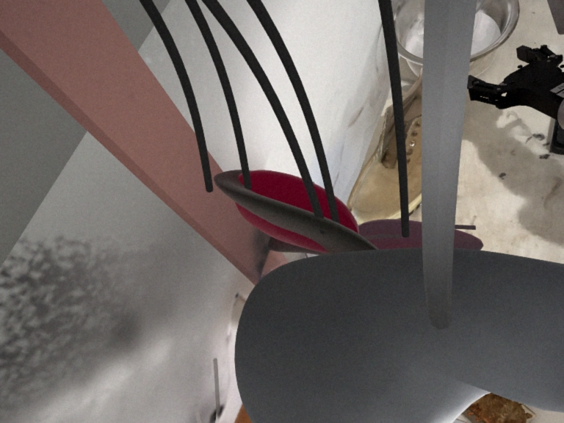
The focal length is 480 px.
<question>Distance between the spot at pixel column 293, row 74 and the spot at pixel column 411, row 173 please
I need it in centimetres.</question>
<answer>about 46.6 cm</answer>
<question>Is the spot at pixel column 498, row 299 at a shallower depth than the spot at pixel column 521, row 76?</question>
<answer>yes</answer>
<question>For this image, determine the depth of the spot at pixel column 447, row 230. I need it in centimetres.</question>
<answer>about 21.5 cm</answer>
